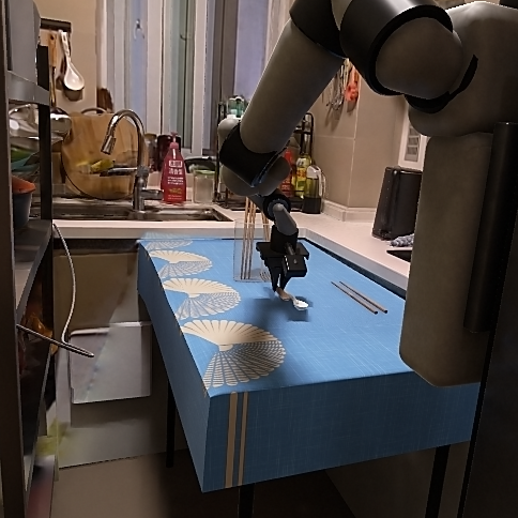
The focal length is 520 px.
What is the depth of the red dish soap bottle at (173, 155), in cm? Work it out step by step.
True size ~ 26.9 cm
Opposite edges: (173, 131), (173, 201)
Apparent size = 201 - 131 = 70 px
Distance from the camera = focal length * true size / apparent size = 520 * 26.9 / 70 = 199.8 cm
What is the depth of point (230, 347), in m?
0.877
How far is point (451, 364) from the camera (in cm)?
57.3
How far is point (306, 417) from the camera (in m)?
0.797
